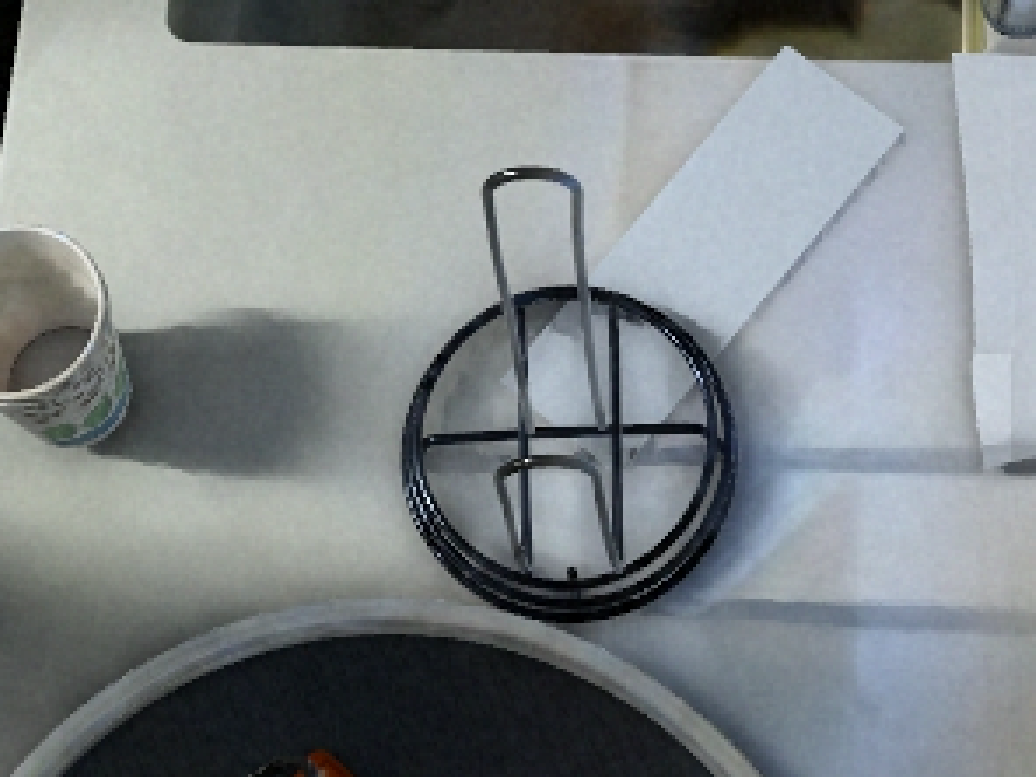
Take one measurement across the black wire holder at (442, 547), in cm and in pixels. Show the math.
True span ~ 15.6 cm
Edge pixels: (434, 357), (737, 458)
Span in the image = sqrt((737 - 434)**2 + (458 - 357)**2) = 319 px
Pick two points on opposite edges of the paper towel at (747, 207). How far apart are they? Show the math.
True span ~ 7.5 cm
Edge pixels: (689, 159), (800, 252)
Span in the image = sqrt((800 - 689)**2 + (252 - 159)**2) = 145 px
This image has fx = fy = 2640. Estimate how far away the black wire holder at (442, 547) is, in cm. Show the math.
Distance = focal length * true span / span in the image = 2640 * 15.6 / 319 = 129.1 cm
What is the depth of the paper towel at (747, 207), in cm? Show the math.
Distance = focal length * true span / span in the image = 2640 * 7.5 / 145 = 136.6 cm
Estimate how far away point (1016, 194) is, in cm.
131.1
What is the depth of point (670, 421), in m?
1.305
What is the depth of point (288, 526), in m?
1.312
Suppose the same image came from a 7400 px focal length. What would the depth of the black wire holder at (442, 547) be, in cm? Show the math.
Distance = focal length * true span / span in the image = 7400 * 15.6 / 319 = 361.9 cm
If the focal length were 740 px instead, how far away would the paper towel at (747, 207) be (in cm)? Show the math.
Distance = focal length * true span / span in the image = 740 * 7.5 / 145 = 38.3 cm
